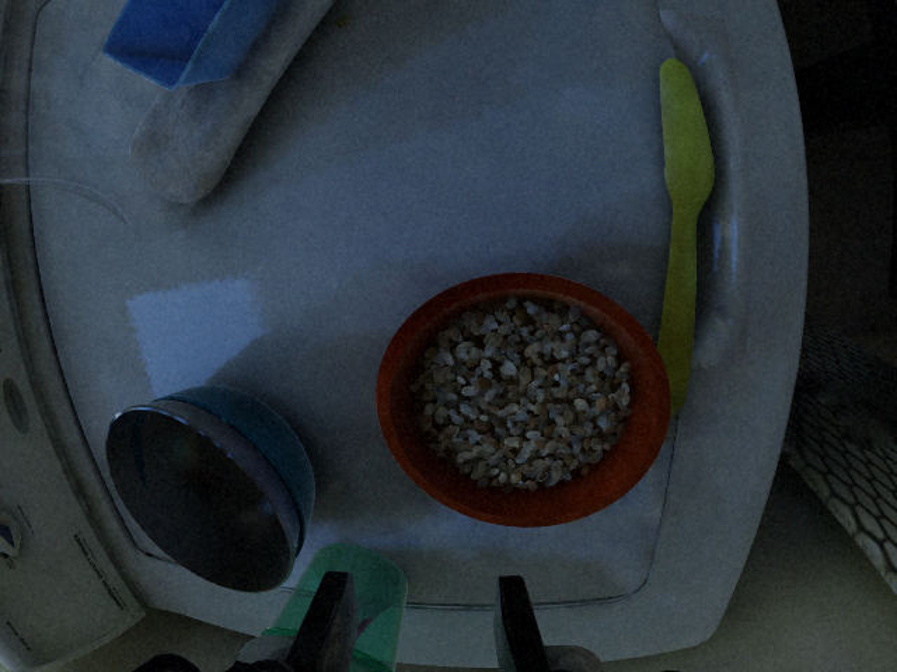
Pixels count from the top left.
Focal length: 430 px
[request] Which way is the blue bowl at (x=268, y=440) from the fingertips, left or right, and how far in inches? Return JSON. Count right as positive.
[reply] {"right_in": -3.0}
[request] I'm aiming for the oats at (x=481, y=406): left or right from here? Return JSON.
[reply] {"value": "right"}
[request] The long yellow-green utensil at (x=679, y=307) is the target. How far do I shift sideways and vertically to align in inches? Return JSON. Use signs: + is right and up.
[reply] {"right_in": 4.4, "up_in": 3.1}
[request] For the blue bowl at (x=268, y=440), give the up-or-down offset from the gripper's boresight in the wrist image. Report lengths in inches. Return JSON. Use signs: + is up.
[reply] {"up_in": 0.7}
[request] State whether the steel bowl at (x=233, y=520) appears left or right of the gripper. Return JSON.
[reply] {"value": "left"}
